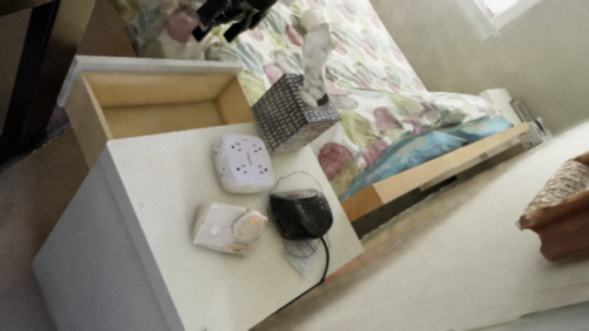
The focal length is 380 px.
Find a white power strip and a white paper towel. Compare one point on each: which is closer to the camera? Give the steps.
White power strip: pixel (243, 163), depth ~ 69.0 cm
White paper towel: pixel (315, 74), depth ~ 76.4 cm
Depths: 69.0 < 76.4
Answer: white power strip
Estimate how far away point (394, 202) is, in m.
2.306
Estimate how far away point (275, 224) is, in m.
0.698
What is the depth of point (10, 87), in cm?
120.8
